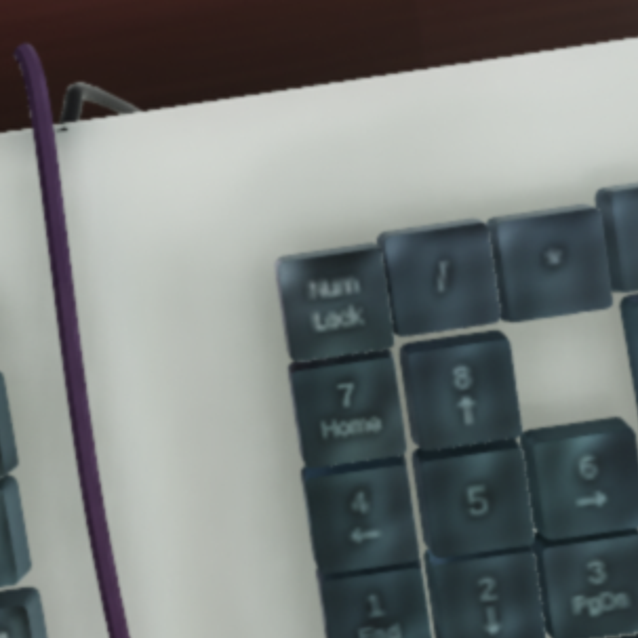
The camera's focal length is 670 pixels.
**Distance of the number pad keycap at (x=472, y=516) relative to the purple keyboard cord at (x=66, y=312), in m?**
0.069

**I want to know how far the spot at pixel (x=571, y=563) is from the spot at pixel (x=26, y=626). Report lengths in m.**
0.083

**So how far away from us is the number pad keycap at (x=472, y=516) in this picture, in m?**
0.108

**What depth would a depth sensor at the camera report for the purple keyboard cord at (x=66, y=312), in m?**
0.102

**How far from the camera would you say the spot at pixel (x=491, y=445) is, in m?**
0.108

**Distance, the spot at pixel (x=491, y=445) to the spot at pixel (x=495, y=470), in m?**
0.004

